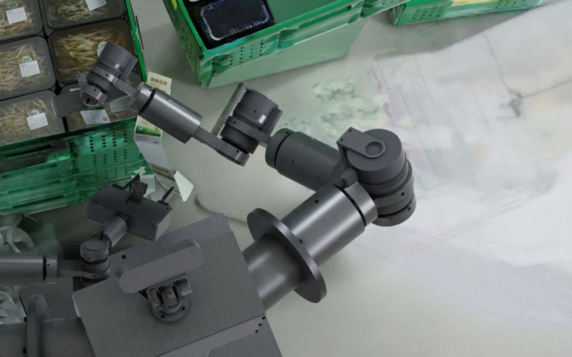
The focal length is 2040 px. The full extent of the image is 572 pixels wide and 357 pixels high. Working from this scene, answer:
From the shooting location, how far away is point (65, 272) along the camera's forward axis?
4.231 m

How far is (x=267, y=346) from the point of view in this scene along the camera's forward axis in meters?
4.739

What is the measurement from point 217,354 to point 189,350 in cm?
85.3

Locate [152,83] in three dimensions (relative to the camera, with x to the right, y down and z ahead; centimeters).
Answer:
(-29.0, -20.6, 441.5)

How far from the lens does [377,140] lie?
395.4 cm

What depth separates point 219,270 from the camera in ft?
12.472

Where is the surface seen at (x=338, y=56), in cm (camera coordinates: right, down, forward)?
(13.6, -31.9, 529.3)

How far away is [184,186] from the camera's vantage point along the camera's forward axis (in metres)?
5.115

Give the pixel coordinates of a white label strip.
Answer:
[156, 156]

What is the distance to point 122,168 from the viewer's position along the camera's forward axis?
4875 millimetres

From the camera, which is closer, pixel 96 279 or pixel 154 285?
pixel 154 285

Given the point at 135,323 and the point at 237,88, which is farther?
the point at 237,88

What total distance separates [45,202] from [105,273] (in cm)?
85.6

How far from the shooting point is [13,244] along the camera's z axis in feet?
16.510

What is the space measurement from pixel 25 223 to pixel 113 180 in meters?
0.296

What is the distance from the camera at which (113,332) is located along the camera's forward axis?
3766mm

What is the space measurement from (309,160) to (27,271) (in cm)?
63.2

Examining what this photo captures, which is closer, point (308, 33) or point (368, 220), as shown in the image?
point (368, 220)
